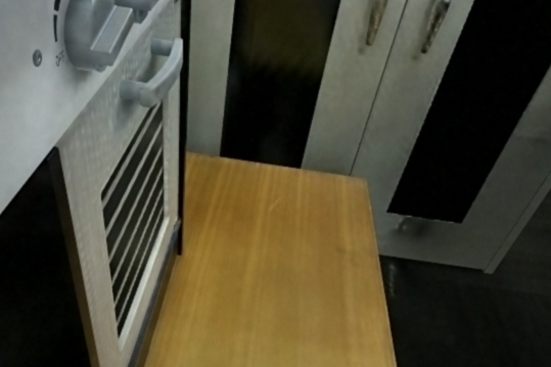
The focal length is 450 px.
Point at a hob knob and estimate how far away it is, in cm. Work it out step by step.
Pixel: (104, 20)
Opposite edges: (65, 18), (122, 45)
Size in the image = √((122 - 65)² + (45 - 18)²) = 63 px
Actual size ≈ 2.9 cm
Distance = focal length · actual size / size in the image = 450 · 2.9 / 63 = 20.7 cm
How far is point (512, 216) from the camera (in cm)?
110.1
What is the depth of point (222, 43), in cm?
88.6
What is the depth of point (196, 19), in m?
0.86
